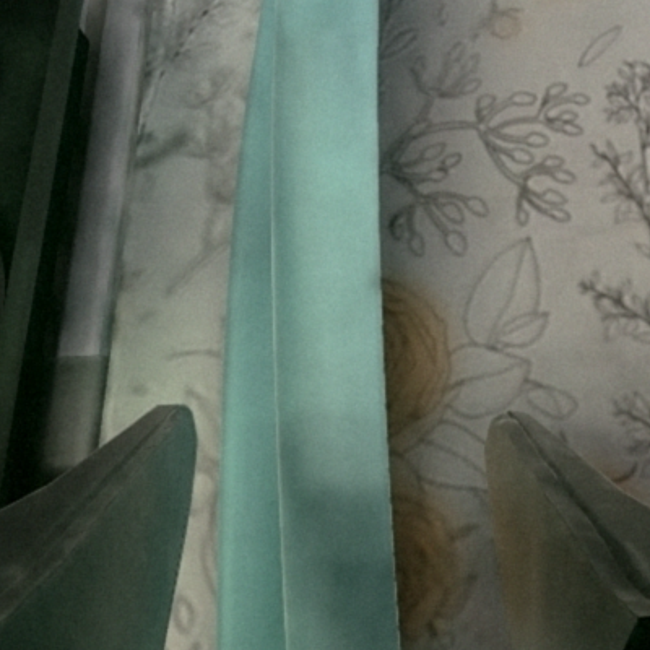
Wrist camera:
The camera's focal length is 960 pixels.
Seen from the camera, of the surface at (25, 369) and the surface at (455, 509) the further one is the surface at (25, 369).
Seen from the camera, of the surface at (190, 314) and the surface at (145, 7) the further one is the surface at (145, 7).
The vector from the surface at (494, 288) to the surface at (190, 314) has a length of 6.6 cm.
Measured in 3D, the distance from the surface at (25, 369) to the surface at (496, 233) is 10.7 cm.
